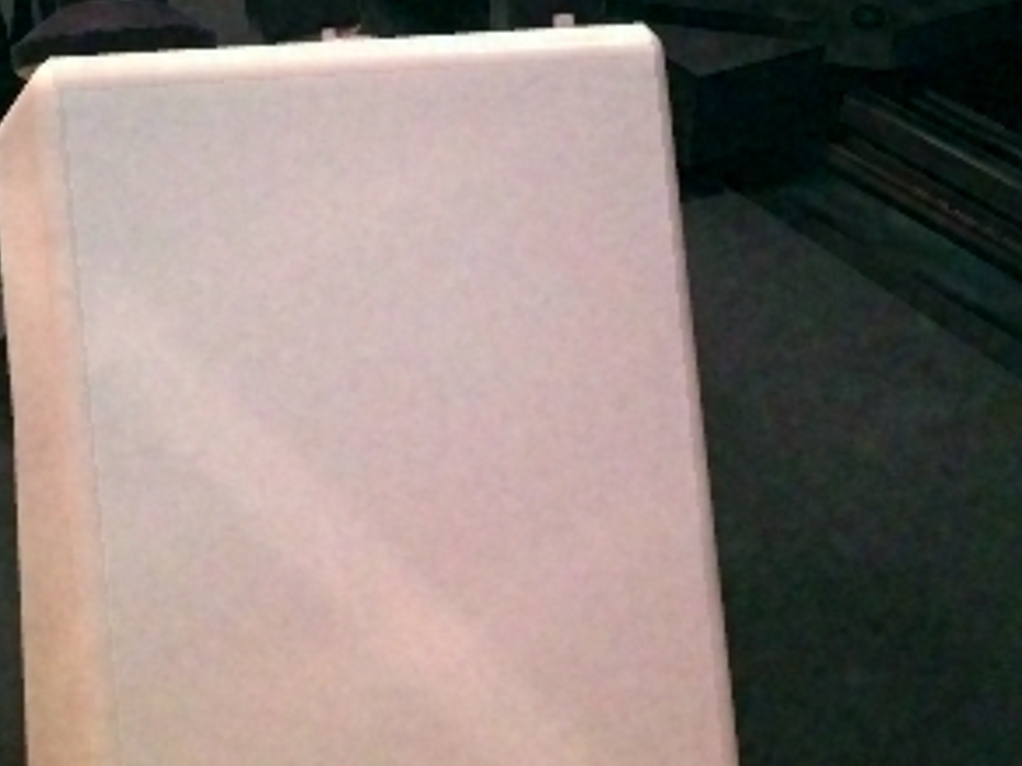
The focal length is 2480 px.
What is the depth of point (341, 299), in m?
0.268
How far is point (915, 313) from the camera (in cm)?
49.9
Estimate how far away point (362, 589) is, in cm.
26.9
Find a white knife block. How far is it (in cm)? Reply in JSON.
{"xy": [418, 585], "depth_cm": 27.1}
